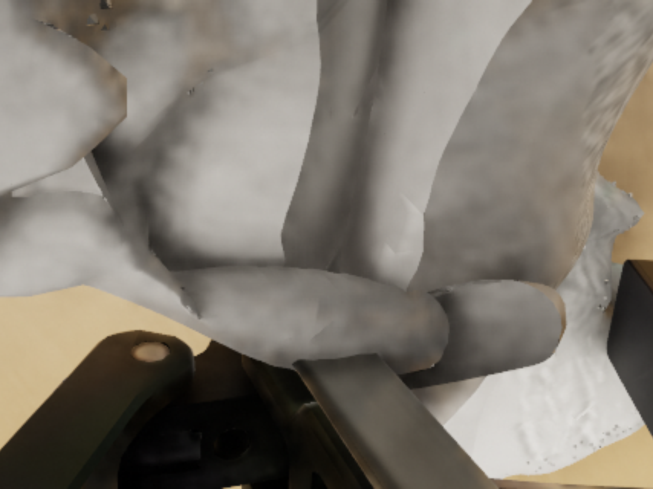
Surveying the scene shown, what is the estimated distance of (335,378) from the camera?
0.103m

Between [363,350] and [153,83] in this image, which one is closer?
[153,83]

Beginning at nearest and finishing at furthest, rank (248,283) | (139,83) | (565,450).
(139,83), (248,283), (565,450)

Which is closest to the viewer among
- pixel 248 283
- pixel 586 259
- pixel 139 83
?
pixel 139 83

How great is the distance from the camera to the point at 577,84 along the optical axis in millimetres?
98

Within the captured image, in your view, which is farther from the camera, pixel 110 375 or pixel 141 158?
pixel 110 375

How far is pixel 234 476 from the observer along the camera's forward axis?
0.412 feet

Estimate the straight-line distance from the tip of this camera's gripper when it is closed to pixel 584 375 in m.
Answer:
0.031

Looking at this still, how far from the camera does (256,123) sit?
9.2 centimetres

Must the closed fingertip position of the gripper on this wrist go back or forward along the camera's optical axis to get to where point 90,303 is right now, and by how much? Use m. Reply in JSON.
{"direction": "forward", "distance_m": 0.031}

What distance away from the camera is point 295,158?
3.71 inches

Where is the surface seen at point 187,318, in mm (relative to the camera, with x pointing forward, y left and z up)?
(99, 16, -8)

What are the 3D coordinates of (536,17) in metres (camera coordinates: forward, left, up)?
(0.086, -0.021, 0.022)

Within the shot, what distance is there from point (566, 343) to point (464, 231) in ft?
0.254

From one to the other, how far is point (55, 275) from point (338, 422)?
35mm

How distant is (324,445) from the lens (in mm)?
97

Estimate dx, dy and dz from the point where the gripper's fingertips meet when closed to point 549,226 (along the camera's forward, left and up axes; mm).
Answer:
(-58, -1, 11)

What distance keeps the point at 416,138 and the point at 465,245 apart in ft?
0.049

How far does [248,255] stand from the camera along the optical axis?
0.101 m

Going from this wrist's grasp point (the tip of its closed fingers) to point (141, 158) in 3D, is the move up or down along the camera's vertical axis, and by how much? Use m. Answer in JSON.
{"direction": "up", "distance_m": 0.018}

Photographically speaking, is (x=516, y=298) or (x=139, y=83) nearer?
(x=139, y=83)

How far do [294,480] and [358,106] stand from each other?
0.047 m

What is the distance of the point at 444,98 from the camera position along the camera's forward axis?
0.312 ft

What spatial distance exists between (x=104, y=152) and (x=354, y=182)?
4.3 centimetres

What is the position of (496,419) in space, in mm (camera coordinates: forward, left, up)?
(193, -38, -39)

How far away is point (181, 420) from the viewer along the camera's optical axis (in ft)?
0.390
